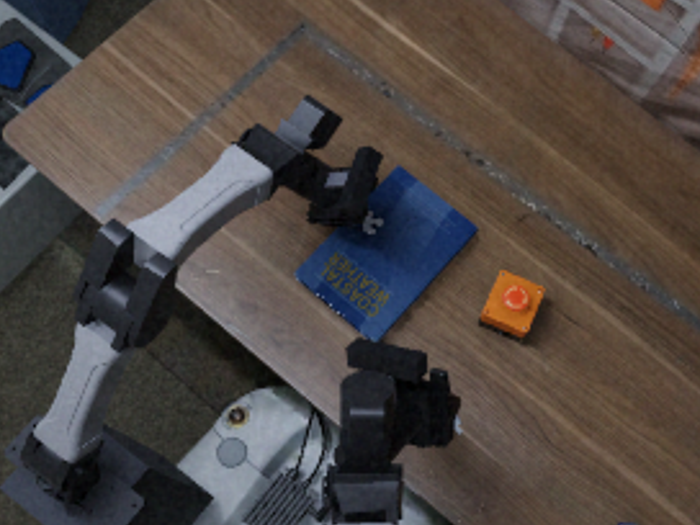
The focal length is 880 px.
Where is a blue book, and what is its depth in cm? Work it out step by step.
Location: (353, 268)
Edges: (334, 311), (437, 196)
Size in the image = √((437 - 334)² + (311 - 196)²) = 154 px
Physical size ≈ 24.3 cm
Depth = focal length · physical size / size in the image = 880 · 24.3 / 154 = 138.9 cm
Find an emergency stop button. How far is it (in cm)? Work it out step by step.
Location: (518, 294)
Edges: (499, 334), (523, 278)
Size in the image = √((523 - 499)² + (334 - 278)²) = 61 px
Physical size ≈ 9.5 cm
Depth = focal length · physical size / size in the image = 880 · 9.5 / 61 = 137.0 cm
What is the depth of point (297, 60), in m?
1.455
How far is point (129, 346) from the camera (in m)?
1.005
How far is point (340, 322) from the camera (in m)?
1.323
